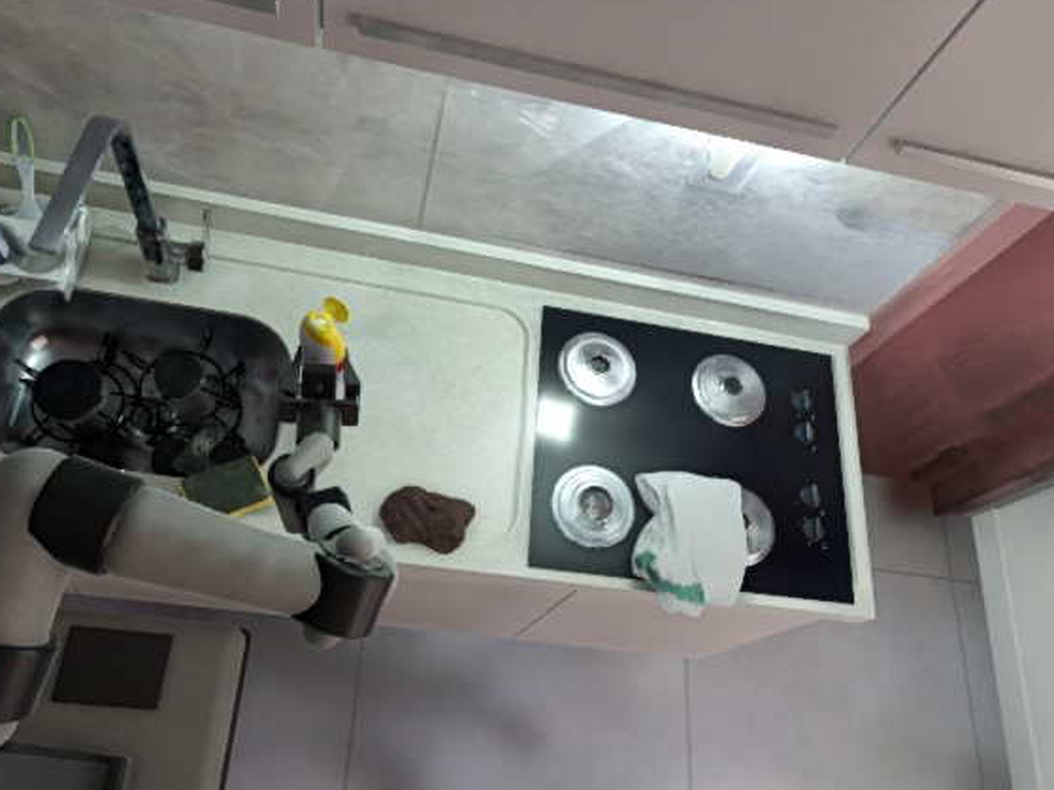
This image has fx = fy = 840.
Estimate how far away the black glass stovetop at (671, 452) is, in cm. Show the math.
Physical span ≈ 55.9 cm
Endpoints: (535, 436), (842, 472)
Apparent span = √((842 - 535)² + (472 - 436)²) = 309 px
Depth = focal length × physical span / apparent span = 840 × 55.9 / 309 = 152.0 cm
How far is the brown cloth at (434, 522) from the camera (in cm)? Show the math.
Physical span ≈ 13.4 cm
Endpoints: (381, 507), (465, 532)
Apparent span = √((465 - 381)² + (532 - 507)²) = 88 px
Depth = focal length × physical span / apparent span = 840 × 13.4 / 88 = 127.9 cm
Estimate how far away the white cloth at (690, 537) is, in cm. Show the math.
Physical span ≈ 22.9 cm
Endpoints: (687, 614), (694, 475)
Apparent span = √((694 - 687)² + (614 - 475)²) = 139 px
Depth = focal length × physical span / apparent span = 840 × 22.9 / 139 = 138.4 cm
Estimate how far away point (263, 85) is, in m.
1.138
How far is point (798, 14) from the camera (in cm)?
60.8
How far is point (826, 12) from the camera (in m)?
0.605
